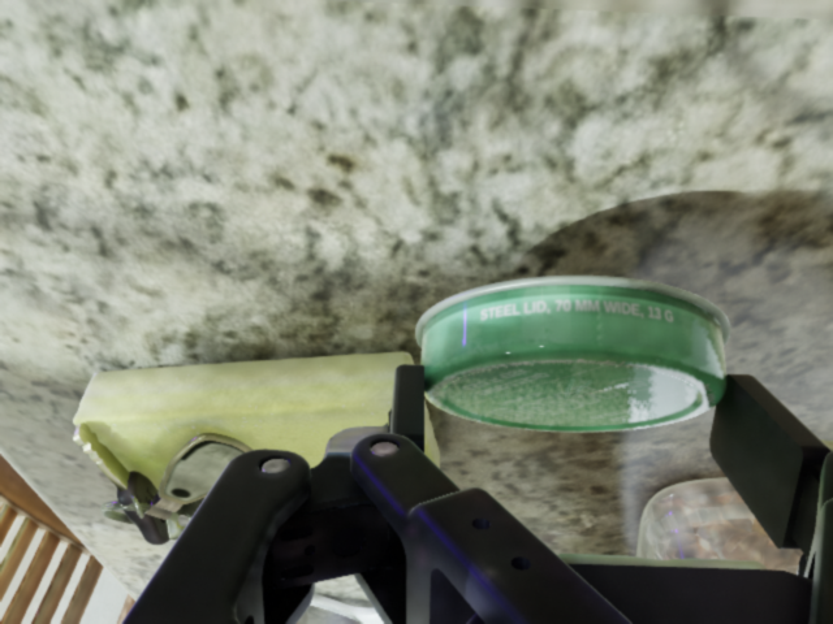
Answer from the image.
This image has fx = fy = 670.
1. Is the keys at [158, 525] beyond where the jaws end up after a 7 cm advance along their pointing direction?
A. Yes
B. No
B
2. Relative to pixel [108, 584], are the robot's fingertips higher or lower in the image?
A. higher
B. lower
A
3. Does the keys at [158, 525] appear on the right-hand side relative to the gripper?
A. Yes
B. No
B
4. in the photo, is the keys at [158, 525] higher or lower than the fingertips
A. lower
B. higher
A
